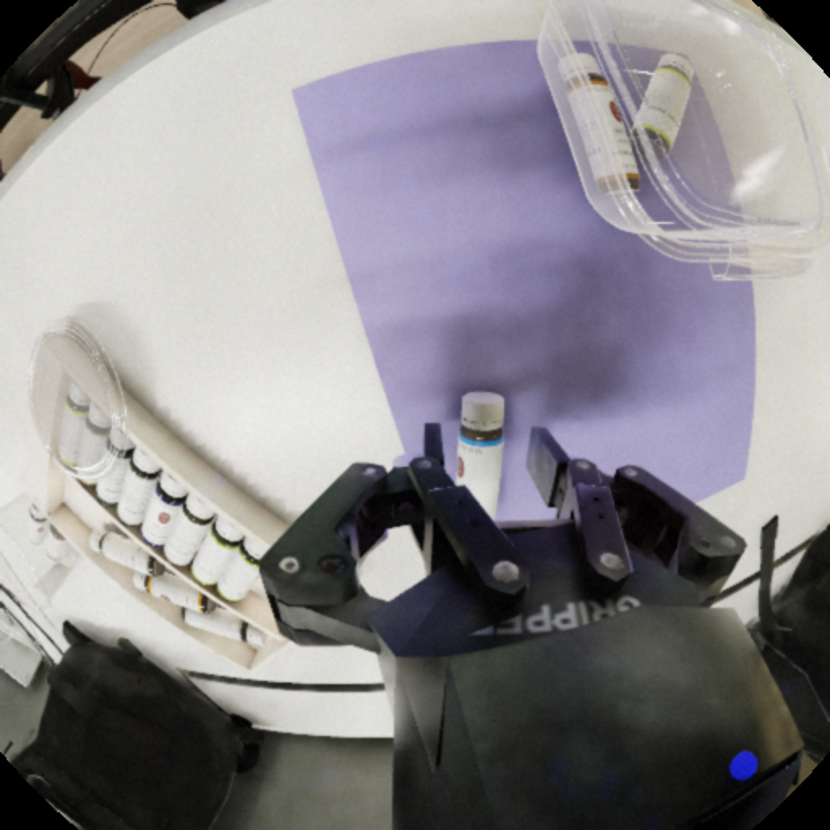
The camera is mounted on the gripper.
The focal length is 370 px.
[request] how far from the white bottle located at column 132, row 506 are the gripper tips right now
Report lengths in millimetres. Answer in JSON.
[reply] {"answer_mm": 238}
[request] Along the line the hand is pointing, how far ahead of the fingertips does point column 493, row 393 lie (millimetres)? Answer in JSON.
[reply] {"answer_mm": 29}
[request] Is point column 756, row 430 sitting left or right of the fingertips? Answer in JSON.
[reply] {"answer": "right"}
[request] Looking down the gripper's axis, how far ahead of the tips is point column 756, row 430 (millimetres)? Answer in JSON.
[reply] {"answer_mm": 30}
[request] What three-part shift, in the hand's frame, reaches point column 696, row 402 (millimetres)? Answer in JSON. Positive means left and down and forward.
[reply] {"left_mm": -153, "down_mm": -12, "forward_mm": 29}
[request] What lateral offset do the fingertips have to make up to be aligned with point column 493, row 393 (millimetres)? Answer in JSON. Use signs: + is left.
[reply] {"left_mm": -9}
